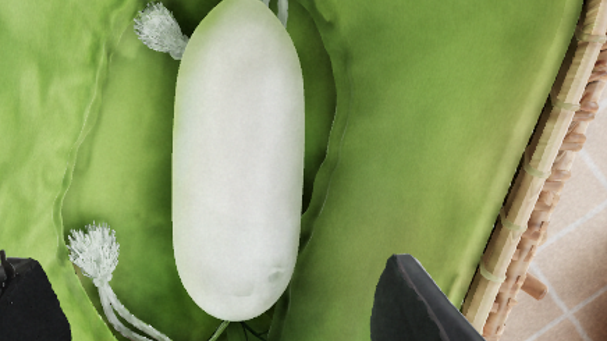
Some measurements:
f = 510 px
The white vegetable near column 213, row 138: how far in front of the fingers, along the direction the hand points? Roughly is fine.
0.09 m in the pointing direction.
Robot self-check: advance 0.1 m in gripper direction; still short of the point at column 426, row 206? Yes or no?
No
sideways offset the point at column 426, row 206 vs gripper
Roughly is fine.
0.06 m right to line up with the point at column 426, row 206.
